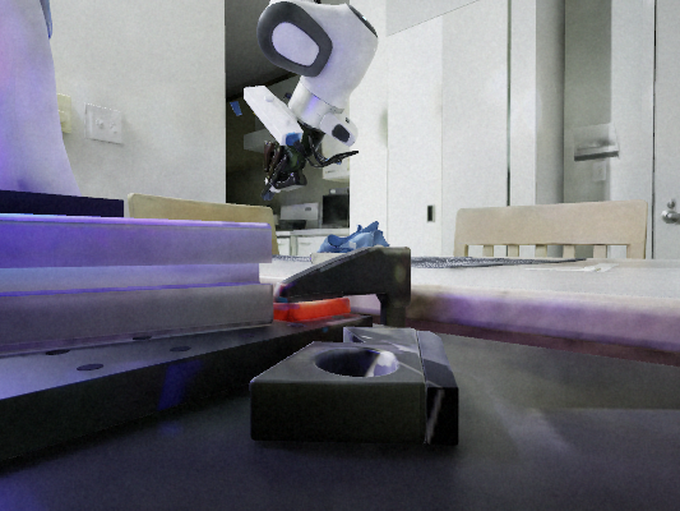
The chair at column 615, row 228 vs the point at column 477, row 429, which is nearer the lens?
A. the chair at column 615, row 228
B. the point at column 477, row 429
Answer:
B
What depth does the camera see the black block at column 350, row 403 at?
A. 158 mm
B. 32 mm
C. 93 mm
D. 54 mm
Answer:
C
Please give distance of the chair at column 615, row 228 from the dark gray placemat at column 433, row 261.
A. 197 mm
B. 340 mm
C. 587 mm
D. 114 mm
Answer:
C
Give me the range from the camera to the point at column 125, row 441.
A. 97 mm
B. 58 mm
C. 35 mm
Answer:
A
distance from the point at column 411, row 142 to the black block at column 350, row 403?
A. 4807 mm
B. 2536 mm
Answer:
B
